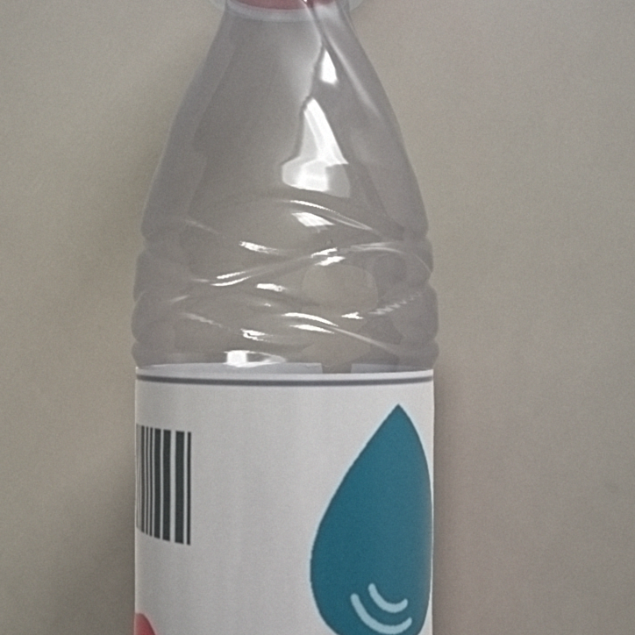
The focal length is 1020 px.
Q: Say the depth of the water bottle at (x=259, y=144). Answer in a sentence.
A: I'd estimate 18.7 centimetres.
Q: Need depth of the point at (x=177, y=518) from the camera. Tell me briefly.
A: 18.8 centimetres, roughly.
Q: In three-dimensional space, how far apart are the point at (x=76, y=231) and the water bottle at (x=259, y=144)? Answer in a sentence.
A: I get 9.6 centimetres.
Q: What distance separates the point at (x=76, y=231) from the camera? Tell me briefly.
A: Approximately 26.7 centimetres.
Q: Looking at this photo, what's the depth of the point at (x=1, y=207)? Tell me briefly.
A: Maybe 27.6 centimetres.
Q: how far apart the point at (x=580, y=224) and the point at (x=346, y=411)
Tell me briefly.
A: Approximately 7.2 centimetres.
